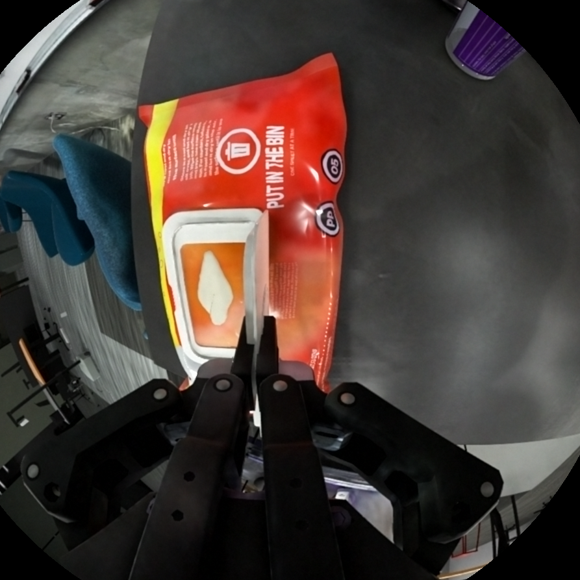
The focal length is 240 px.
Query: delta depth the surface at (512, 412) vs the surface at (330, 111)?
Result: 67mm
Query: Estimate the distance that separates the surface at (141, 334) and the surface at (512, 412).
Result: 2064mm
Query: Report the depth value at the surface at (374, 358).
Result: 197mm
